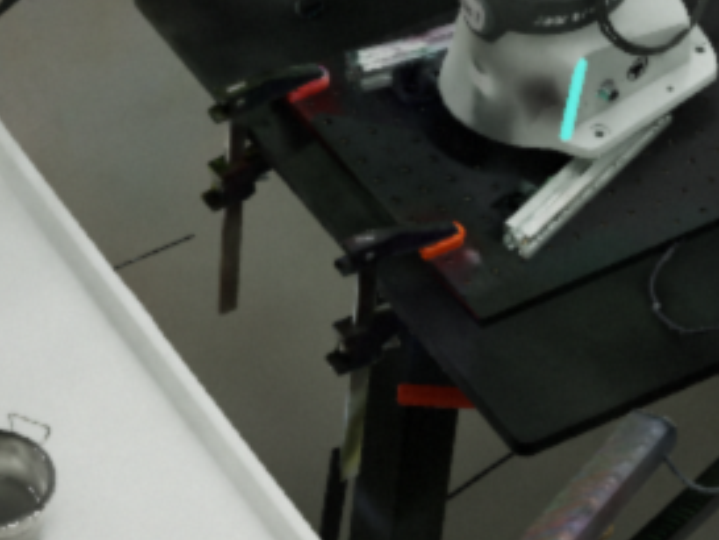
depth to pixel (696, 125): 2.81 m
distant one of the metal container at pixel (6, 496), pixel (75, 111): Pixel (75, 111)
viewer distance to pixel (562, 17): 2.64 m
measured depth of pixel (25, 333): 2.78 m
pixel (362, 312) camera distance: 2.70 m
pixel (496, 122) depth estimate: 2.72 m
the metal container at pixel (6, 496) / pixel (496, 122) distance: 0.48 m
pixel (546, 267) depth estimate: 2.69 m
